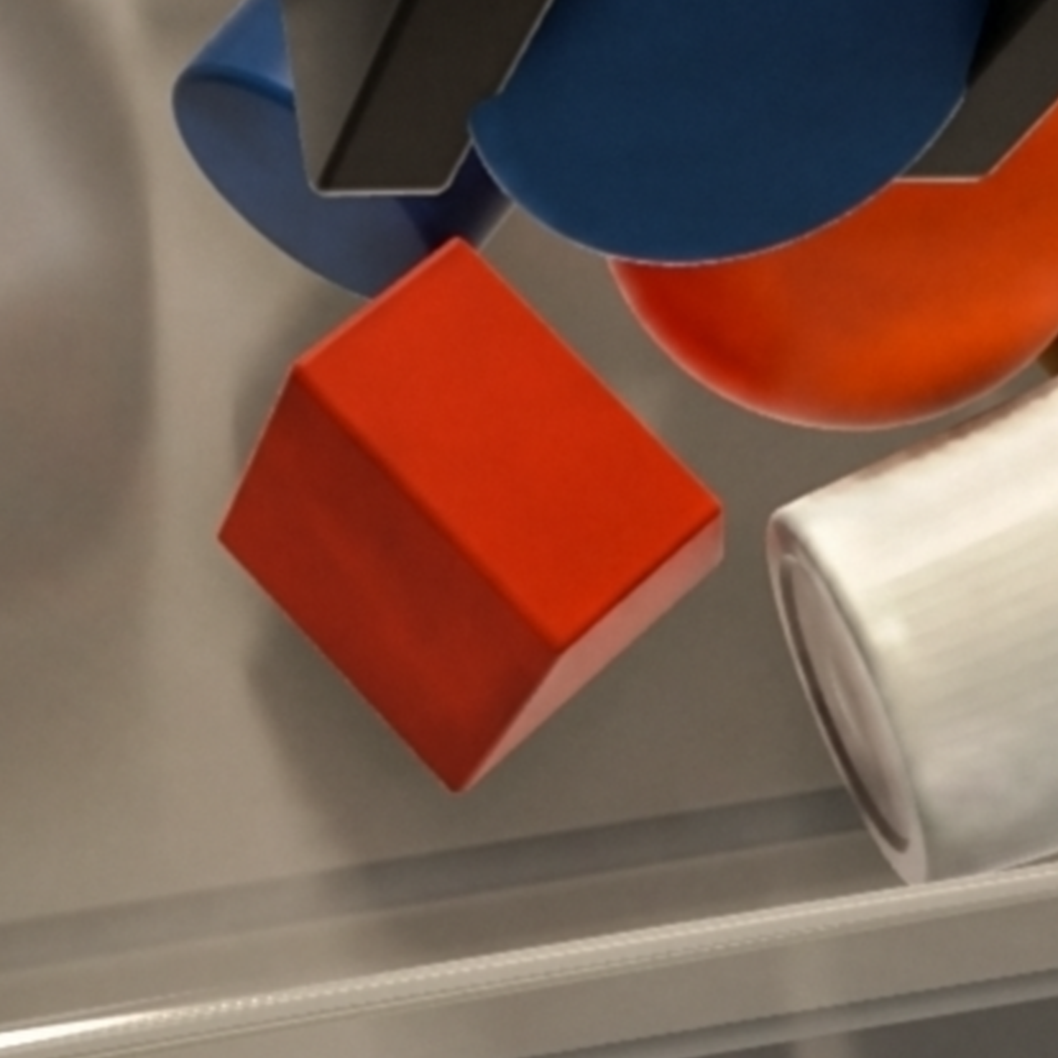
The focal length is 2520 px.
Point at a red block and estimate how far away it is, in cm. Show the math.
Location: (433, 448)
Edge pixels: (309, 350), (602, 667)
Size in the image = √((602 - 309)² + (667 - 350)²) = 432 px
Real size ≈ 4.1 cm
Distance = focal length · real size / size in the image = 2520 · 4.1 / 432 = 23.9 cm
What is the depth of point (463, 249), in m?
0.23
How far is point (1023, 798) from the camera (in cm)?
21.7
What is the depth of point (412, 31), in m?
0.12
